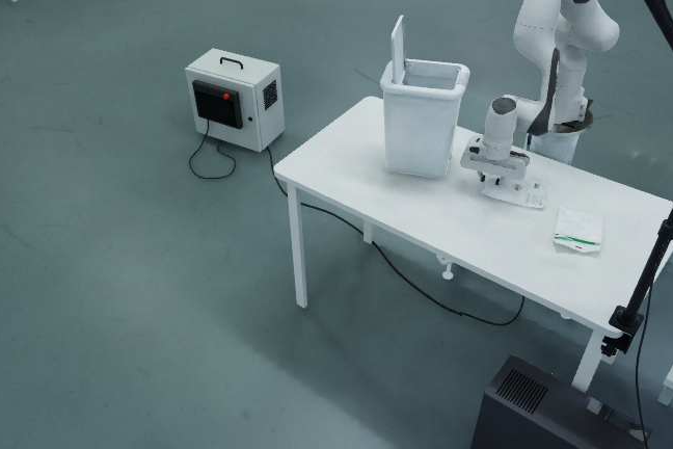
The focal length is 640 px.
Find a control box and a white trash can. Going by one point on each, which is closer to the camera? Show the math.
Control box: at (223, 103), depth ~ 341.5 cm
White trash can: at (427, 108), depth ~ 196.4 cm
Depths: 196.4 < 341.5
Closer to the camera: white trash can
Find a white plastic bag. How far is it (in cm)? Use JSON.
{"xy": [570, 229], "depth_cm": 189.2}
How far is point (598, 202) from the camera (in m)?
1.99
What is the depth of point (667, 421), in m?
2.23
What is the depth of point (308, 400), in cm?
240.2
